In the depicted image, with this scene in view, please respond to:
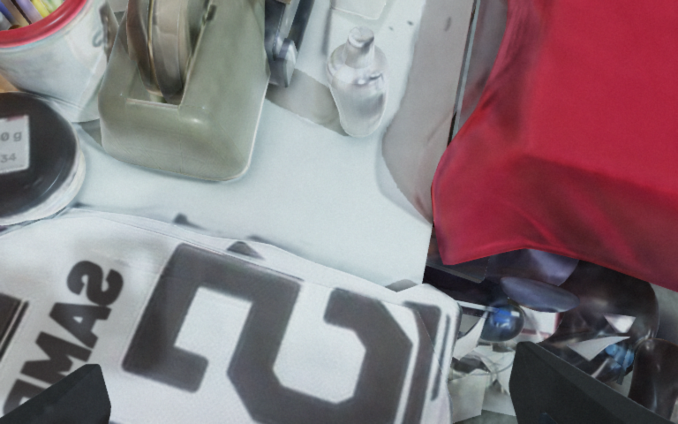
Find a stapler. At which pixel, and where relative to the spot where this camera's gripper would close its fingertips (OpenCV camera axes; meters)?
(286, 35), offset (-0.032, -0.162, 0.246)

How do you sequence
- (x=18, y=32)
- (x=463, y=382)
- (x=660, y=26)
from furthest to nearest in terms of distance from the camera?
(x=463, y=382) > (x=660, y=26) > (x=18, y=32)

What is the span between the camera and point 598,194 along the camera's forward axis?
0.28 metres

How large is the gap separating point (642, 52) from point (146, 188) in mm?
318

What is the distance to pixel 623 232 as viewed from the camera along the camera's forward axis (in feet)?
0.99

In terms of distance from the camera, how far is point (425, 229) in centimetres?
34.1

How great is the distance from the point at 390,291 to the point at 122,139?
19.3 cm

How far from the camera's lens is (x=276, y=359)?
0.29 metres

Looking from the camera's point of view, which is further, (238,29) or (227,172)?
(227,172)

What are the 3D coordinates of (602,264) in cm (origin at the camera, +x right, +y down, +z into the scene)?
(19.4, 3.9, 36.6)

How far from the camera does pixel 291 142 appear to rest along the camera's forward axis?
359mm

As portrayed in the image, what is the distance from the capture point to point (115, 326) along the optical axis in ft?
0.99

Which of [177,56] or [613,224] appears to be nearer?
[177,56]

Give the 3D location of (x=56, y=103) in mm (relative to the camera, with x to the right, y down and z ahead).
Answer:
(-185, -71, 325)

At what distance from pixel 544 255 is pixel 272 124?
0.59 meters

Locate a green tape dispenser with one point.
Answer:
(207, 99)

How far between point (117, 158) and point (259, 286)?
0.452 feet

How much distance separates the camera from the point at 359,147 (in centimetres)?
36.0

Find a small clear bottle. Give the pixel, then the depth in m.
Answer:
(349, 69), 0.281 m

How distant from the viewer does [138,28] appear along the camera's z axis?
271 mm
